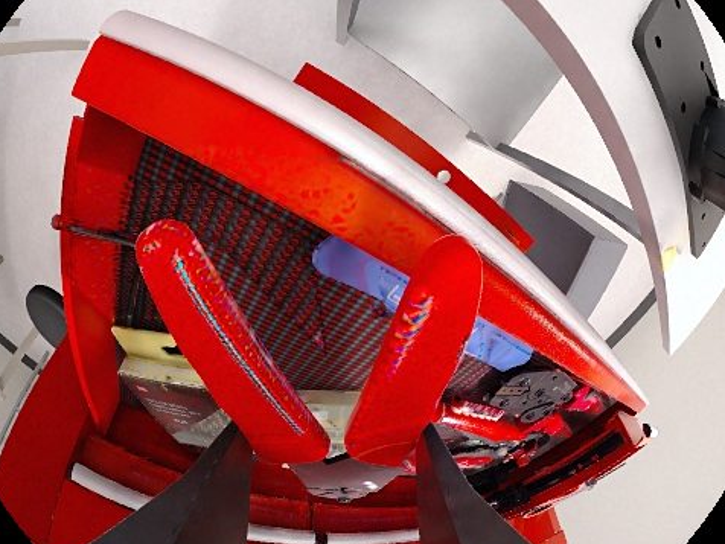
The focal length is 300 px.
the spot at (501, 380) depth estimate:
146 mm
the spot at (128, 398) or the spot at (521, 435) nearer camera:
The spot at (128, 398)
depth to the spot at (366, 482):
103 mm
